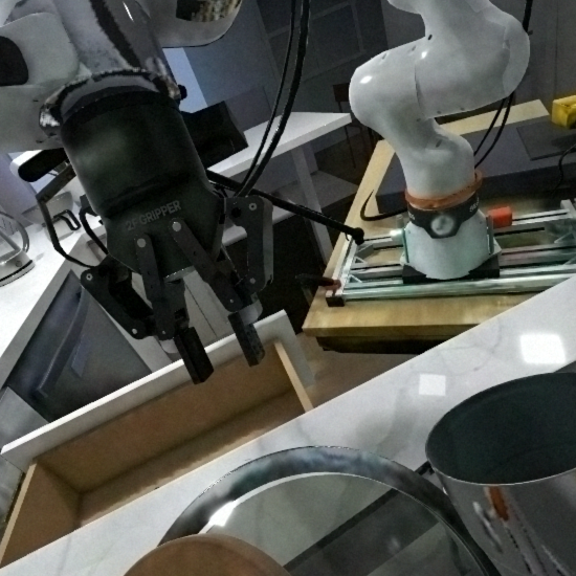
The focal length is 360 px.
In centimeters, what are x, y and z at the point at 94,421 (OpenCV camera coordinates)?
(-32.8, 22.8, 59.5)

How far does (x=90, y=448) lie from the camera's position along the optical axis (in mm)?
603

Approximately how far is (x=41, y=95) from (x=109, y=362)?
47.18 inches

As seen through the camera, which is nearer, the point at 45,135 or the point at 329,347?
the point at 45,135

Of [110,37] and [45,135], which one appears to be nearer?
[110,37]

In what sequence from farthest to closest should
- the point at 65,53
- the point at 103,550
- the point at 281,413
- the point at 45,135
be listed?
the point at 281,413, the point at 103,550, the point at 45,135, the point at 65,53

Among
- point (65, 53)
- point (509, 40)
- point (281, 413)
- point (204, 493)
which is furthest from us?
point (281, 413)

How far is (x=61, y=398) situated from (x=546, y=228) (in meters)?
1.18

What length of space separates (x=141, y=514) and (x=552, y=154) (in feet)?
3.39

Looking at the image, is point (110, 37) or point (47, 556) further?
point (47, 556)

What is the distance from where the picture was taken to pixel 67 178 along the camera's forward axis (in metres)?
0.24

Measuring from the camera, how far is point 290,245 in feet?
5.64

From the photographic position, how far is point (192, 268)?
0.737 ft

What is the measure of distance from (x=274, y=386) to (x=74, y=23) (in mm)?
590

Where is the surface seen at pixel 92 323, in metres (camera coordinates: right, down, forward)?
(-0.685, 0.126, 1.233)

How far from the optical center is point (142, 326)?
234mm

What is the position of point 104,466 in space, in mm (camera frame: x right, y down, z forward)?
(-330, 322, 629)

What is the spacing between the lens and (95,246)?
152.1 centimetres

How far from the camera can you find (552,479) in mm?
95

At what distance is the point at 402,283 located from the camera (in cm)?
73.1

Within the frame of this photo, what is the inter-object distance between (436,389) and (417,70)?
440 millimetres

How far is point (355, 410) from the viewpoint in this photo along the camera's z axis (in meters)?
0.35

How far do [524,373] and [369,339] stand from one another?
16.83 inches
